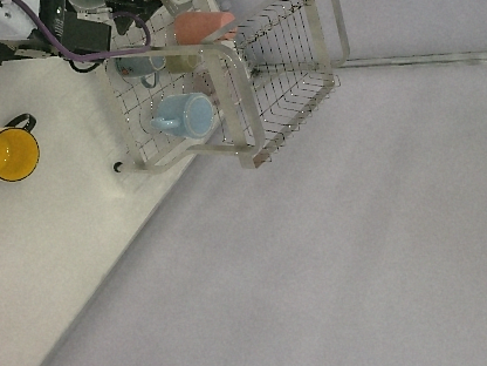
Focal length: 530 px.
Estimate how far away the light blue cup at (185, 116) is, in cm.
119.2
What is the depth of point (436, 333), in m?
0.815
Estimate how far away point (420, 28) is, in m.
1.324
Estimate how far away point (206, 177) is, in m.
1.331
